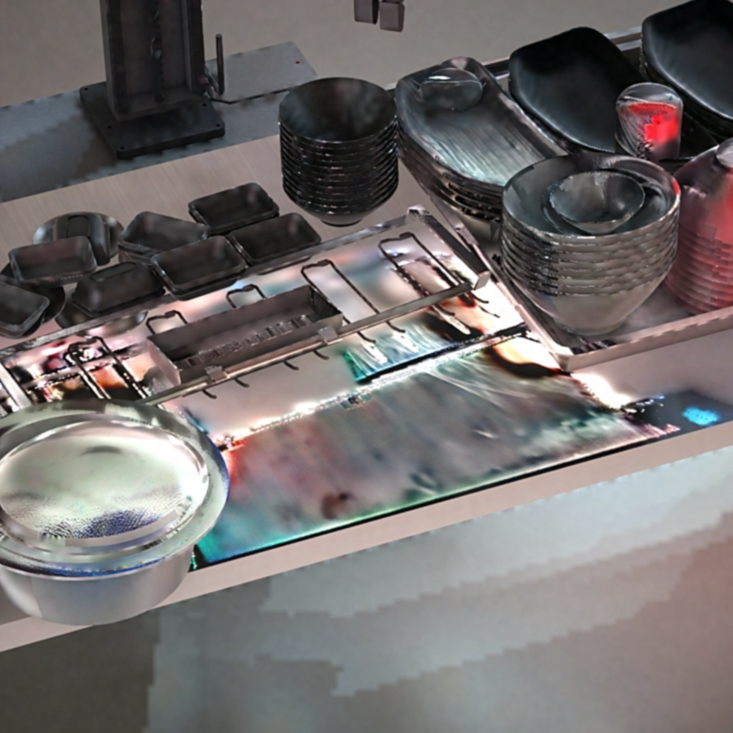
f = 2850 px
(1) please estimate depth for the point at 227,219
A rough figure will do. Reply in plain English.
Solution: 3.3 m.
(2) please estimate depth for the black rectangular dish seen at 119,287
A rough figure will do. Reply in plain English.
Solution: About 3.1 m from the camera.
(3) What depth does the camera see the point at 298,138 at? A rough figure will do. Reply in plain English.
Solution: It's roughly 3.2 m from the lens.
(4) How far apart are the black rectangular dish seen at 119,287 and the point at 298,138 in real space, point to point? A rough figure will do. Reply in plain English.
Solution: My estimate is 0.3 m.
